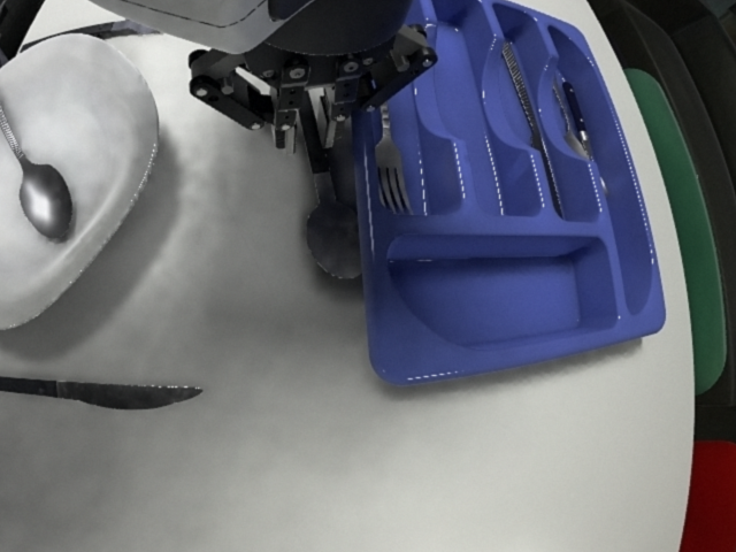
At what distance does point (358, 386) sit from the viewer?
0.796 feet

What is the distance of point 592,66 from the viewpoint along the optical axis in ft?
1.03

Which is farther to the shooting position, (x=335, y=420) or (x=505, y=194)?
(x=505, y=194)

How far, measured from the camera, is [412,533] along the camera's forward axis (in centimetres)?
23.1

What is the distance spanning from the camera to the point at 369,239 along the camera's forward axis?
0.705ft

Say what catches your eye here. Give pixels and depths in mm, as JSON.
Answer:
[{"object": "fork", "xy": [392, 155], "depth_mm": 273}, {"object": "spoon", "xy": [338, 232], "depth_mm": 257}, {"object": "black handled knife", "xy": [120, 395], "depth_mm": 201}]

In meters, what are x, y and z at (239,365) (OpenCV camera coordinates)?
(-0.081, 0.056, 0.227)

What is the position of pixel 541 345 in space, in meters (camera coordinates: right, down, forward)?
(0.114, 0.046, 0.231)

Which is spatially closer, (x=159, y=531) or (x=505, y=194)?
(x=159, y=531)

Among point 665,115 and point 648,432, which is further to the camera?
point 665,115

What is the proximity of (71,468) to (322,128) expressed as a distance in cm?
29.5

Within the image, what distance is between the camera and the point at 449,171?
248 millimetres

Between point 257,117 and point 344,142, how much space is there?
0.301 ft

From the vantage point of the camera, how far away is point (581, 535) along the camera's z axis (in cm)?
26.3

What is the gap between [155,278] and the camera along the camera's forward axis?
0.22m

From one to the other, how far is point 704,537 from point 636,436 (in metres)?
0.47

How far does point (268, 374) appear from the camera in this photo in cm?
23.0

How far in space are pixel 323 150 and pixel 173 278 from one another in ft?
0.45
